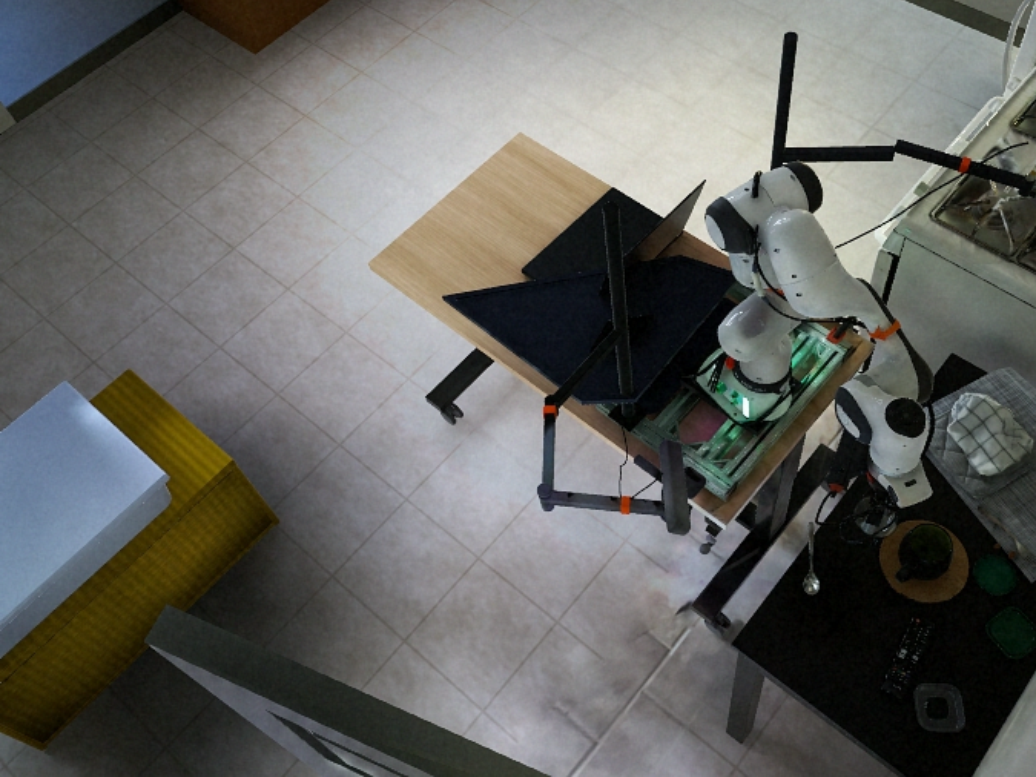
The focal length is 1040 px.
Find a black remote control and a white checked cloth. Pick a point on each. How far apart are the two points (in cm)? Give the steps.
Black remote control: at (907, 648), depth ≈ 208.2 cm
White checked cloth: at (1004, 452), depth ≈ 226.8 cm
Gap across the image ≈ 46.0 cm
Depth gap = 226.8 − 208.2 = 18.6 cm
Distance = √(gap across the image² + depth gap²) = √(46.0² + 18.6²) = 49.6 cm
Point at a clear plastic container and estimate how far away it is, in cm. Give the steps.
Position in the image: (956, 700)
Edges: (914, 707), (963, 707)
Apparent size = 963 − 914 = 49 px
True size ≈ 9.1 cm
Distance = focal length × true size ÷ apparent size = 1040 × 9.1 ÷ 49 = 193.1 cm
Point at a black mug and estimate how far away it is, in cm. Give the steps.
Position in the image: (930, 542)
Edges: (923, 524), (923, 580)
Apparent size = 580 − 524 = 56 px
True size ≈ 11.4 cm
Distance = focal length × true size ÷ apparent size = 1040 × 11.4 ÷ 56 = 211.7 cm
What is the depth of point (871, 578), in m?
2.192
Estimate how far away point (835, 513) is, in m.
2.279
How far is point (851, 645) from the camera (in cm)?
211.6
